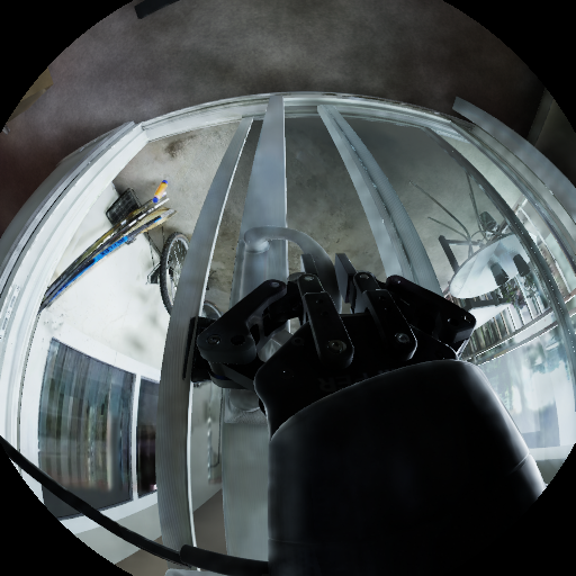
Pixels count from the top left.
Point (187, 325) closer than 40 centimetres to the lens? (Y/N)
Answer: Y
Tell me: point (104, 289) or point (155, 348), which is nearer the camera?
Answer: Point (104, 289)
Estimate depth: point (233, 109). Round it. Write numbers in words.
Answer: Seventy-seven centimetres
